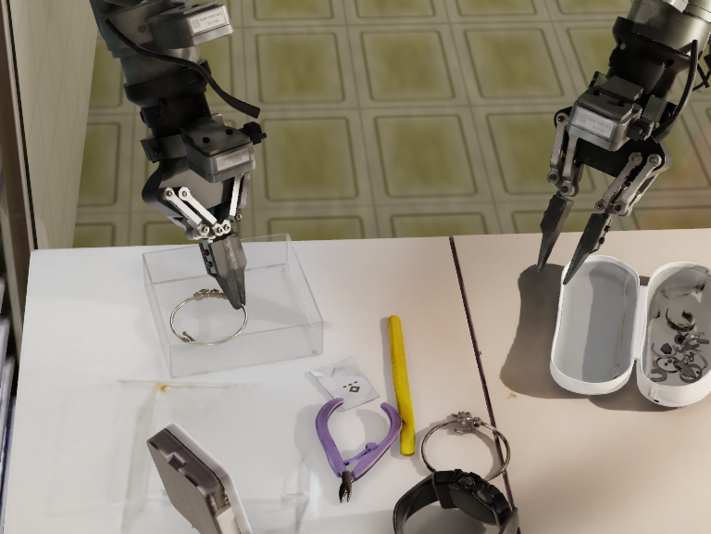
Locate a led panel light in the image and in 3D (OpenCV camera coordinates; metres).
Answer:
(220, 502), at (-0.086, 0.150, 1.084)

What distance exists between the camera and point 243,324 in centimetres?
134.7

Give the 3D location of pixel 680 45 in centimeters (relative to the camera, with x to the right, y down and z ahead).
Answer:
(23.8, -16.2, 124.0)

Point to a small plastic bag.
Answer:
(351, 388)

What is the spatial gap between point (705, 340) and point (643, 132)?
8.31 inches

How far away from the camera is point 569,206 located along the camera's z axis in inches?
51.52

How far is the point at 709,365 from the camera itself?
1.324 meters

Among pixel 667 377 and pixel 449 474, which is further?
pixel 667 377

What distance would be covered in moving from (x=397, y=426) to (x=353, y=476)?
6.1 centimetres

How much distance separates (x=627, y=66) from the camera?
1263 millimetres

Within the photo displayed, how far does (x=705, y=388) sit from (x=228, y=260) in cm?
38.6

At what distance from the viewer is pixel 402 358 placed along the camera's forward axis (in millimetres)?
1332

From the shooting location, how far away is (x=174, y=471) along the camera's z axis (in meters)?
1.096

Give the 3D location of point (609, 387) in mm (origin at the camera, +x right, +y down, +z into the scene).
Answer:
(195, 92, 1298)

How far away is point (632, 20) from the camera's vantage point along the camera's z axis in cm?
125.4

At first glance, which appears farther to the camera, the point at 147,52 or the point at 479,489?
the point at 147,52

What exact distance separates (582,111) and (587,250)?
0.124 meters

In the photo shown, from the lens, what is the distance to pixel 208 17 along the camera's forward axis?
4.075ft

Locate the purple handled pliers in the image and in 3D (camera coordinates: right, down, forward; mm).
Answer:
[335,459], at (-15, 140, 1235)

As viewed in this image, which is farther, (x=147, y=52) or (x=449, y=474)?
(x=147, y=52)

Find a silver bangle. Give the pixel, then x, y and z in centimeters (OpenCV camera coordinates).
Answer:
(464,420), at (8.2, 11.5, 127.0)

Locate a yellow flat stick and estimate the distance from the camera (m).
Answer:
[407,438], 1.259 m
